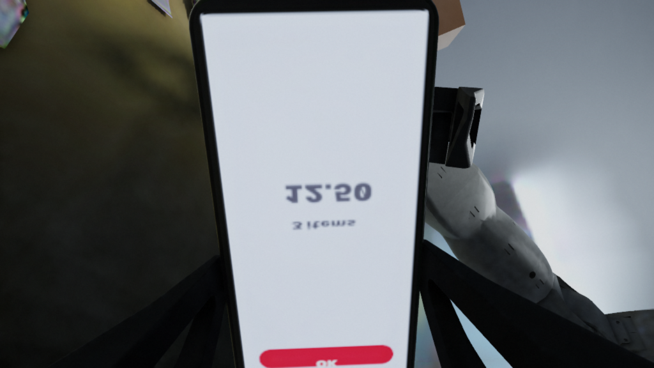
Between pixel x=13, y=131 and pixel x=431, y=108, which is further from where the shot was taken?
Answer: Pixel x=13, y=131.
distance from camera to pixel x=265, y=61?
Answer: 87 mm.
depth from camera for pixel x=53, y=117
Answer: 163 mm.
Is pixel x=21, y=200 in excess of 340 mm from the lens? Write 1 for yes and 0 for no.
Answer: 0
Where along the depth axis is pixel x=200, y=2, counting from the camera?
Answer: 82 mm.
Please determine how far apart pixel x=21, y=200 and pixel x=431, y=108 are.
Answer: 194 mm.
